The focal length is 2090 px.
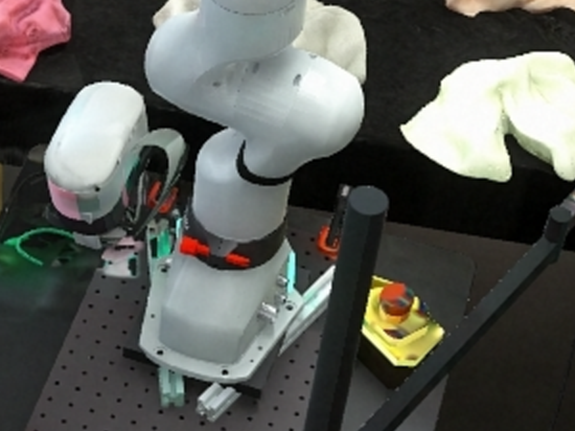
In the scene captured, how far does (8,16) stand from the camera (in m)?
2.726

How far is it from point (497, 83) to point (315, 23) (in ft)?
0.829

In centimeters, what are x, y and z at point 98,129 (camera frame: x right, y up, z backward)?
(-22.3, 10.2, -246.7)

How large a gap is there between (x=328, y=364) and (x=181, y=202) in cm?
92.6

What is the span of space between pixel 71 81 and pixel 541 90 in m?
0.627

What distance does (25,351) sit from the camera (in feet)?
8.254

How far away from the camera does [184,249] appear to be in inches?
95.15

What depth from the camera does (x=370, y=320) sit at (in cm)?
250.7

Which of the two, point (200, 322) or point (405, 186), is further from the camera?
point (405, 186)

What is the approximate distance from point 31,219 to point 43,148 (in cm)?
12.8

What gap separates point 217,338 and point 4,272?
32.5 centimetres

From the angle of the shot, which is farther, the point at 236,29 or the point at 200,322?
the point at 200,322

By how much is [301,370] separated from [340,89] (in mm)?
423

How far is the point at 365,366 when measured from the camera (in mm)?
2558

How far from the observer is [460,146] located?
2694 mm

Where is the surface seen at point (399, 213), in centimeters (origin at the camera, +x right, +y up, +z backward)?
(15.0, 0.3, -280.0)

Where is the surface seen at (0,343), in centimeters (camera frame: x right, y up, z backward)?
(-34.6, -15.5, -252.0)

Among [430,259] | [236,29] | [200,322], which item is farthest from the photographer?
[430,259]

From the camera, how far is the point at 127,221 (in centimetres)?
266.5

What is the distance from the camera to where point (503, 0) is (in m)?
2.895

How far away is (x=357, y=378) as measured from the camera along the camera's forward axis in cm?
254.5

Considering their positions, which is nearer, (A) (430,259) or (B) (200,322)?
(B) (200,322)

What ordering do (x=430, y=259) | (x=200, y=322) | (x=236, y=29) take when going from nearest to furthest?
(x=236, y=29), (x=200, y=322), (x=430, y=259)
